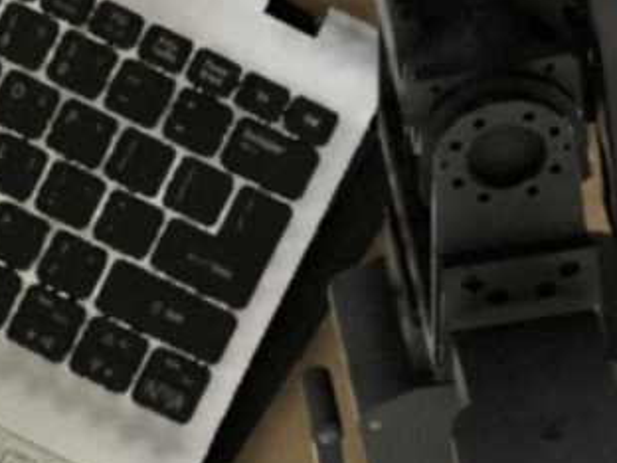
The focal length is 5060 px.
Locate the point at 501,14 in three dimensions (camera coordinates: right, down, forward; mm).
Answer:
(47, -53, 1237)

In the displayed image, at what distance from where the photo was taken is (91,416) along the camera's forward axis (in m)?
1.463

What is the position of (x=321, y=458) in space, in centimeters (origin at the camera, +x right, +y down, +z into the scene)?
(0.3, 6.0, 133.5)

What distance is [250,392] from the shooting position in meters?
1.472

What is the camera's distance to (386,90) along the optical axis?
1.332 metres

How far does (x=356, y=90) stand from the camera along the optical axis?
1479 mm

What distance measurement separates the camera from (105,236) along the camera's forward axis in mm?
1470

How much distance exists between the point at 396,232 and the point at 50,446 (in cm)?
18.4

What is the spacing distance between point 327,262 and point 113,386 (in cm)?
7.3

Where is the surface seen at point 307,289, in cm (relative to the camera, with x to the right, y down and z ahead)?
(0.0, 1.7, 147.6)

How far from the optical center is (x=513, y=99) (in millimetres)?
1218

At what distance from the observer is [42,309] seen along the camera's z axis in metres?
1.466

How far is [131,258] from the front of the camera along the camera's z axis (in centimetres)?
147.1

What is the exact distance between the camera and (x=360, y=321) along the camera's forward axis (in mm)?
1328
